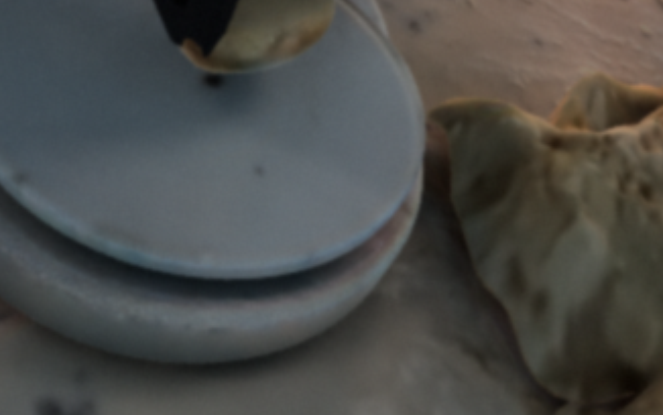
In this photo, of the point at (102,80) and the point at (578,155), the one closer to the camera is the point at (102,80).
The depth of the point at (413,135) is 11 inches.
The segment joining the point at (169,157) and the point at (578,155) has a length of 5 inches.
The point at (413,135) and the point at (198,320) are 4 inches apart.
